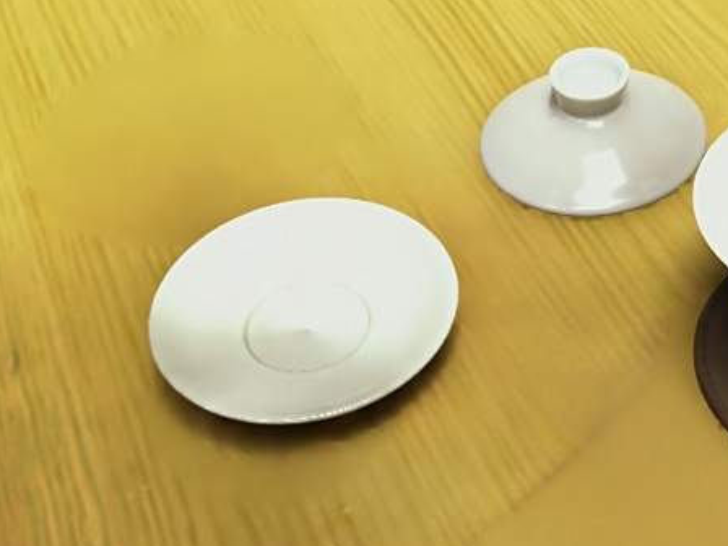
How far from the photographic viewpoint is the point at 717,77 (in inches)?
20.80

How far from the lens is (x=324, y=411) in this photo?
420 millimetres

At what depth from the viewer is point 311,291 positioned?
1.547 feet

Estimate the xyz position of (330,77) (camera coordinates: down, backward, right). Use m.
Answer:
(-0.070, -0.559, -0.012)

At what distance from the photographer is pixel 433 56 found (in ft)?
1.836

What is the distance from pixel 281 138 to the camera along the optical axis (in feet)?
1.765

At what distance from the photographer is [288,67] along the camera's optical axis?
56.7cm

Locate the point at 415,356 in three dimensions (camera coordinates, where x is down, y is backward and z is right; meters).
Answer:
(0.024, -0.432, 0.014)

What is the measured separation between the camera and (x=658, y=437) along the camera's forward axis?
0.420 meters

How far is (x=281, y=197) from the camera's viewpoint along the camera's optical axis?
516 mm
